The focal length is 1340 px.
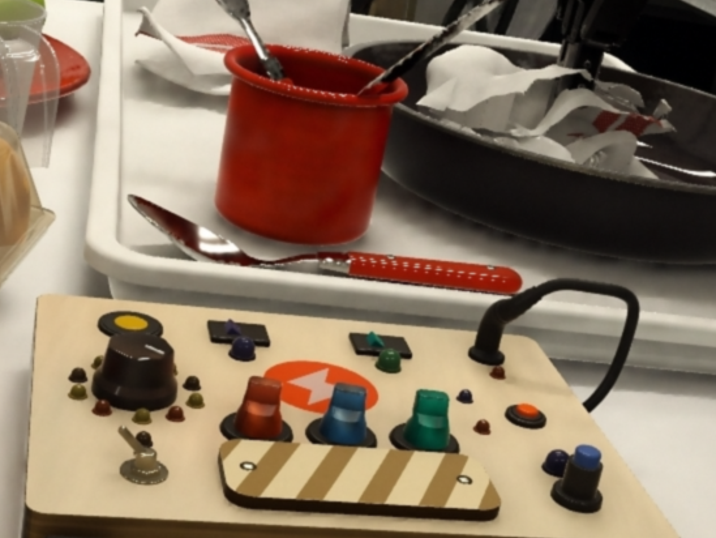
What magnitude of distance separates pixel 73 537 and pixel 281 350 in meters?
0.138

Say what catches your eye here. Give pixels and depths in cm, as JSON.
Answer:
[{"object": "red handled spoon", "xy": [219, 250], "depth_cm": 62.4}, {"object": "fork", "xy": [227, 0], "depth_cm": 68.8}, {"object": "red mug", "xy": [331, 159], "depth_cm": 64.0}, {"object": "knife", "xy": [387, 75], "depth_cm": 61.5}]

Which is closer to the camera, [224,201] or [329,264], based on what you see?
[329,264]

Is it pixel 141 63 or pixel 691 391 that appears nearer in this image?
pixel 691 391

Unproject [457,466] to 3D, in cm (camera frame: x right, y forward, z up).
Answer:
(3.1, 41.6, -6.1)

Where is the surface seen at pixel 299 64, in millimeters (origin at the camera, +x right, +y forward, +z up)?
(-31, 700, 107)

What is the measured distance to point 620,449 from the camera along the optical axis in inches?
20.61

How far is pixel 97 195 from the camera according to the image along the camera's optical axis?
597 millimetres

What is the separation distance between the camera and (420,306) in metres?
0.555

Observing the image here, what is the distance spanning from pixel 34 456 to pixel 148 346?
0.186 feet

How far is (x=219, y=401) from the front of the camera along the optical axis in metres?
0.437

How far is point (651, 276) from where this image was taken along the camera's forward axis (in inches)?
28.08

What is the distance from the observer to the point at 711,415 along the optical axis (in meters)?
0.570

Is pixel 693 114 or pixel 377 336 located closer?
pixel 377 336

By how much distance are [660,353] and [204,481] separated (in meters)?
0.274

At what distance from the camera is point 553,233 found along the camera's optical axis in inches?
27.74

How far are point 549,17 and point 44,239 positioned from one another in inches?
86.54

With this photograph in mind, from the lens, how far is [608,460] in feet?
1.472
